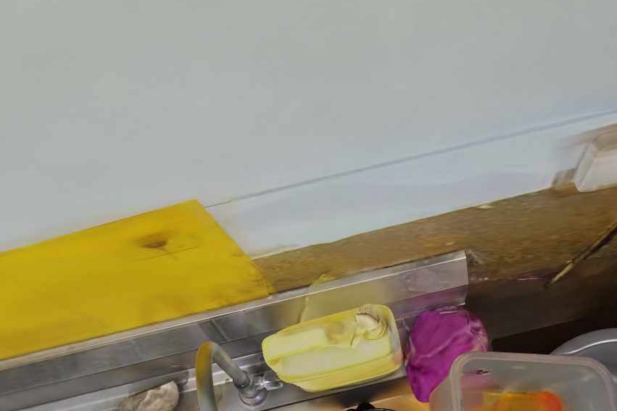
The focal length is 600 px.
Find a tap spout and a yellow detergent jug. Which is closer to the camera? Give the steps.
Tap spout: pixel (205, 385), depth ≈ 58.1 cm
Yellow detergent jug: pixel (310, 356), depth ≈ 69.2 cm
Depths: 58.1 < 69.2
Closer to the camera: tap spout
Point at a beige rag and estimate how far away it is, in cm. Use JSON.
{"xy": [146, 406], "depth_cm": 84.0}
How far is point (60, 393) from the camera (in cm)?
86.1
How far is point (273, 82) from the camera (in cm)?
39.8
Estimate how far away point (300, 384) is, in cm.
76.2
